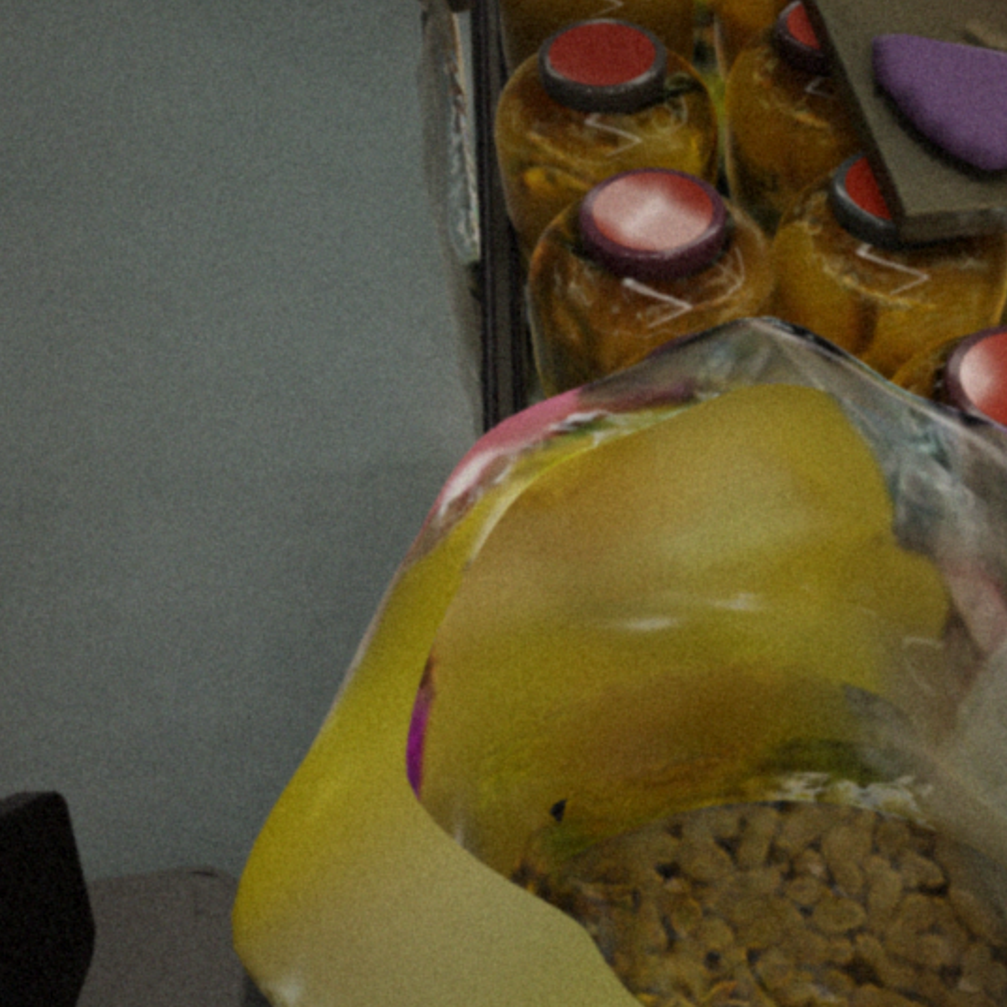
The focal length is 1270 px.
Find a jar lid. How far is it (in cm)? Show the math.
Location: (566, 57)
Opposite edges: (537, 65), (666, 65)
Size in pixels = 666 - 537 = 129 px
Real size ~ 7.2 cm
Distance = focal length * real size / size in pixels = 1270 * 7.2 / 129 = 70.9 cm
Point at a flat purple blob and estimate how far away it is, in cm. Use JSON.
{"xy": [921, 76], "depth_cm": 64.2}
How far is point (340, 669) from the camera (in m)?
1.412
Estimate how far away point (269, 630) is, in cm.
144.4
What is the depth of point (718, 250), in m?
0.628
